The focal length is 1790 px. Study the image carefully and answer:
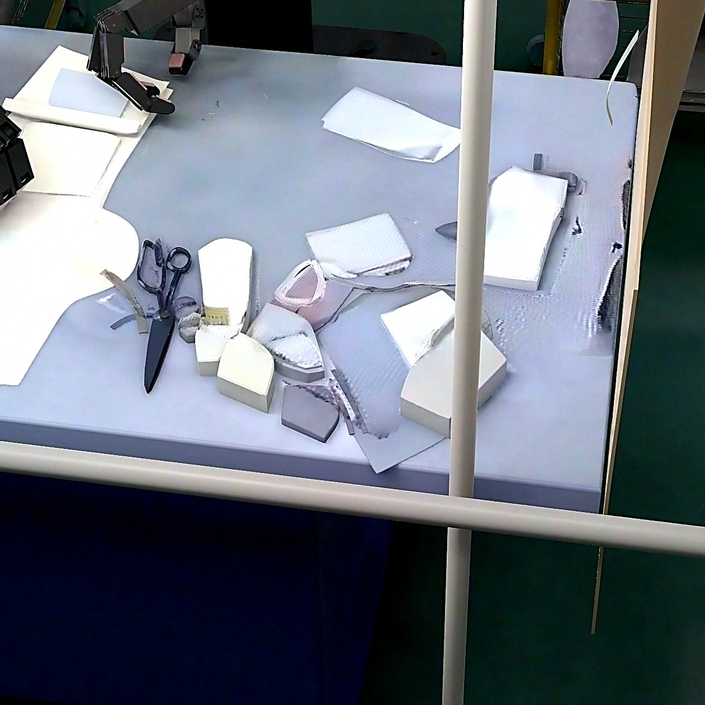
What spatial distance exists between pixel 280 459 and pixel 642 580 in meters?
1.011

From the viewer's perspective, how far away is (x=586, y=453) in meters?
2.042

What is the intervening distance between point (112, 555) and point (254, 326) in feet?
1.384

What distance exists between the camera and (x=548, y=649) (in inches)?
109.98

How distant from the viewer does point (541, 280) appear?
2230 millimetres

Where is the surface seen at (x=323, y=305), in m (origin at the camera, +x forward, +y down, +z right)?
(2.203, -0.058, -0.036)

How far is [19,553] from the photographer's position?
2.410 metres

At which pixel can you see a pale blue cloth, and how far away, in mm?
(369, 375), 2126 mm

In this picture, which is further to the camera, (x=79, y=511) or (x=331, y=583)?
(x=331, y=583)

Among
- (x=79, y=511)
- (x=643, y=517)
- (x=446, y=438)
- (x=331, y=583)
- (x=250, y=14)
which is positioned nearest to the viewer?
(x=446, y=438)

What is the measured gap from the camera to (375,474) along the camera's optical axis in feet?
6.744

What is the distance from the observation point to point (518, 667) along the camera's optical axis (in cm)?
277.2

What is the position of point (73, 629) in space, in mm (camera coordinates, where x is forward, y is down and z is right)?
(2528, 391, -394)

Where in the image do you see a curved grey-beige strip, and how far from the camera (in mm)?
[131,299], 2218 mm

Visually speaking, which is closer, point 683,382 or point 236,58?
point 236,58

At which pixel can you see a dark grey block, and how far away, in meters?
(306, 408), 2.074 meters

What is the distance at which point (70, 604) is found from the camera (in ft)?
8.144

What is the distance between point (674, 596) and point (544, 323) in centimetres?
84.5

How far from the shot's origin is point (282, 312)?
217.3 cm

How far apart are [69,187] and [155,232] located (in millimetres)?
142
